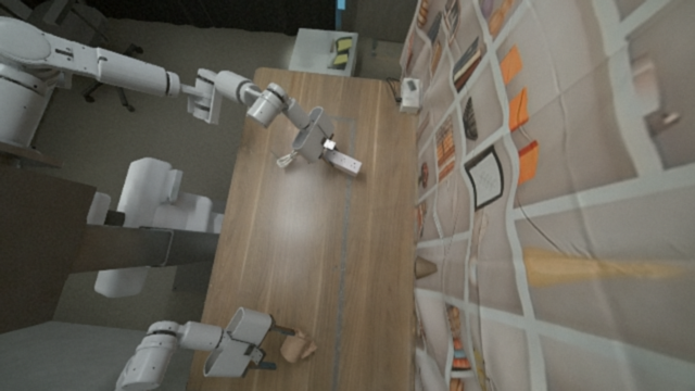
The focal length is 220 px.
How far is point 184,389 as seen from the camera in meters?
1.032

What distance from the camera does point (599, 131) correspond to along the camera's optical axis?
0.811 ft

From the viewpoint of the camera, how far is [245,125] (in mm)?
934

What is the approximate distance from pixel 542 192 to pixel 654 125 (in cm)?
12.0

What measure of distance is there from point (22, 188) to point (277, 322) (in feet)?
2.251

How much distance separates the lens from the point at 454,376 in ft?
1.692

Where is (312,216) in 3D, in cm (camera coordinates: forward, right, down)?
(85.7, -13.7, 8.2)

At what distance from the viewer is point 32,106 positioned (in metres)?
0.454

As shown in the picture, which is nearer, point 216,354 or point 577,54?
point 577,54

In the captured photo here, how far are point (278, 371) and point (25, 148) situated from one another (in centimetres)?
85.0

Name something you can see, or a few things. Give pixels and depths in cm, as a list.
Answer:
- white power strip [341, 164]: 81.4 cm
- tan bandage wrap [298, 350]: 70.3 cm
- white power outlet box [414, 91]: 94.0 cm

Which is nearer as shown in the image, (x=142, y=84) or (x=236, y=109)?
(x=142, y=84)

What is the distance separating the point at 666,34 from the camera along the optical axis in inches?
8.12

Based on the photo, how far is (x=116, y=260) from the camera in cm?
63.6

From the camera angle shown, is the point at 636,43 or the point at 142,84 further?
the point at 142,84

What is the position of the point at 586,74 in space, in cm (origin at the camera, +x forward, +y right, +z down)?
(27.3, 29.5, -14.9)

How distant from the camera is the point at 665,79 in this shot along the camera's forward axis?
20.2 cm

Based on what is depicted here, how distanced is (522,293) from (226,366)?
66.7cm
